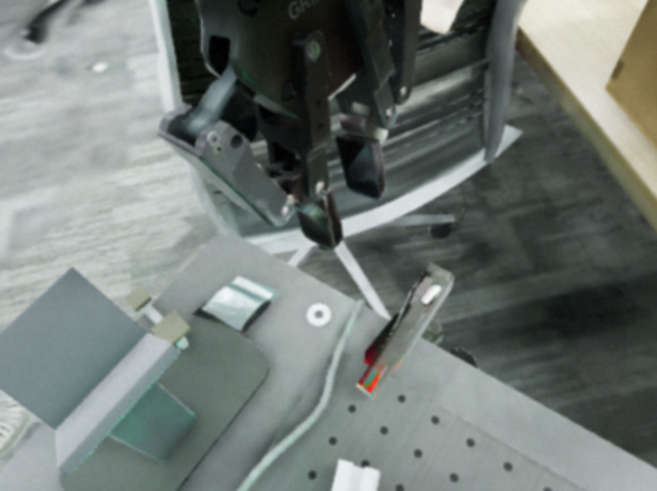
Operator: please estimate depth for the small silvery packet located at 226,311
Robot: That's 15.8 in.
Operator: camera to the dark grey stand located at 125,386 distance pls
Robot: About 8.3 in.
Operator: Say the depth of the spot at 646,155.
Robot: It's roughly 20.8 in from the lens.
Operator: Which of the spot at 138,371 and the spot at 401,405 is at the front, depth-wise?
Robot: The spot at 138,371 is nearer the lens.
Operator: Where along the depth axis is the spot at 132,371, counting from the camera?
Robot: The depth is 8.8 in.
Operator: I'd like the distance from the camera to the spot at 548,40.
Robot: About 25.3 in.
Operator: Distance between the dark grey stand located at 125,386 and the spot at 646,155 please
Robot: Estimated: 21.5 in.
